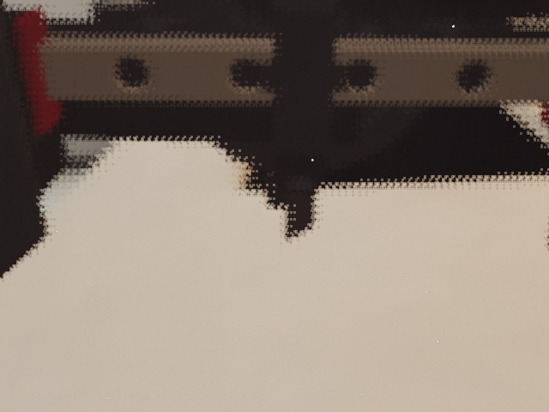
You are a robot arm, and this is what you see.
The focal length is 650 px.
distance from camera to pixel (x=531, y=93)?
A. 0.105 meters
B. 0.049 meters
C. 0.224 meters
B
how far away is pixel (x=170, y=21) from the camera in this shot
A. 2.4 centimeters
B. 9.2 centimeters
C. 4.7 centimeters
C
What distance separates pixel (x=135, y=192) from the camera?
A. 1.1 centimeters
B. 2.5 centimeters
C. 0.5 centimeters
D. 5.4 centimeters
D
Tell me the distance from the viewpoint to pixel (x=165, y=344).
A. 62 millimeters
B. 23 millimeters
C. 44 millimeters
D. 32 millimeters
A
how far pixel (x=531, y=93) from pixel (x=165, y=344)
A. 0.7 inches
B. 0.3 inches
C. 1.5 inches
C
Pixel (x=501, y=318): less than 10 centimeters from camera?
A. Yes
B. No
A
